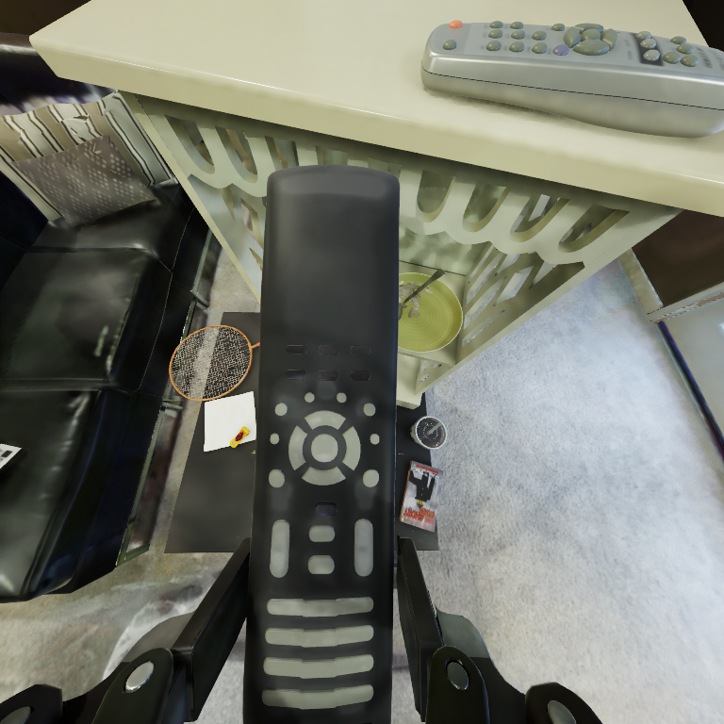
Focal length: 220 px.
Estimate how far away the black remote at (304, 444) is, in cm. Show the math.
Actual span: about 5.4 cm
Edge pixels: (255, 443), (395, 447)
Span in the image = sqrt((395 - 255)^2 + (447 - 443)^2) = 140 px
Distance = focal length * actual span / span in the image = 220 * 5.4 / 140 = 8.5 cm
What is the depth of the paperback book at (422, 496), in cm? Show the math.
Actual span: about 10.9 cm
Edge pixels: (404, 493), (439, 499)
Span in the image = sqrt((439 - 404)^2 + (499 - 493)^2) = 36 px
Distance = focal length * actual span / span in the image = 220 * 10.9 / 36 = 66.6 cm
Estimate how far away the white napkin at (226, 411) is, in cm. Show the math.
Actual span: about 14.9 cm
Edge pixels: (223, 397), (232, 439)
Span in the image = sqrt((232 - 223)^2 + (439 - 397)^2) = 43 px
Distance = focal length * actual span / span in the image = 220 * 14.9 / 43 = 76.2 cm
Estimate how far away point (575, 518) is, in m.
1.053
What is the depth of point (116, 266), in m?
0.946
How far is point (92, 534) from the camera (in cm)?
75.8
